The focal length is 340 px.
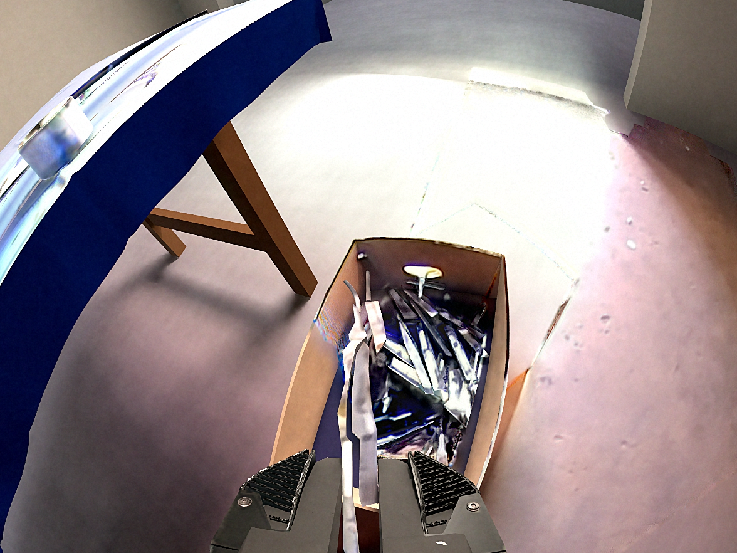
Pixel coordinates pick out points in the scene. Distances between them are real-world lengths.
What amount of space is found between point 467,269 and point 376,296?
0.633 ft

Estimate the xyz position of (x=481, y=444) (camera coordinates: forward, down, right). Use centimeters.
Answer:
(44.5, 24.9, 16.7)

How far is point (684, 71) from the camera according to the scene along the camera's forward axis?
2.398ft

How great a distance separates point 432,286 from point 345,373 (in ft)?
1.687

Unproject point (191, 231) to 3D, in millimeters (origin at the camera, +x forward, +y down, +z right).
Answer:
(786, -112, -452)

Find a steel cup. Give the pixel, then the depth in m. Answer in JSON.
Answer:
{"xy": [59, 142], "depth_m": 0.130}

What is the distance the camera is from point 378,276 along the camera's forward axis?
67.8 cm

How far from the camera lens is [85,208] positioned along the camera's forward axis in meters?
0.143

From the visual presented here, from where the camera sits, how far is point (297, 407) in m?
0.511

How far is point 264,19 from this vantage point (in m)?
0.221

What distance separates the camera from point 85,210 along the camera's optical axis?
143 millimetres

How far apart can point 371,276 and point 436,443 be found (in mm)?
341

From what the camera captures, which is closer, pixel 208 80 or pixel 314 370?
pixel 208 80

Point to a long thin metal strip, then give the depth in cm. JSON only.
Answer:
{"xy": [360, 407], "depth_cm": 15.2}

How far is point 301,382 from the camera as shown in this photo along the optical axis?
20.53 inches

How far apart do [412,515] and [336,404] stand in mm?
520

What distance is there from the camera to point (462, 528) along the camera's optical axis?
0.089 metres

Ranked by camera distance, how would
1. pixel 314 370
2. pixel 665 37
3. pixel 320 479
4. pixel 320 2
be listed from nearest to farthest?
pixel 320 479, pixel 320 2, pixel 314 370, pixel 665 37

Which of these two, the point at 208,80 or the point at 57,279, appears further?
the point at 208,80
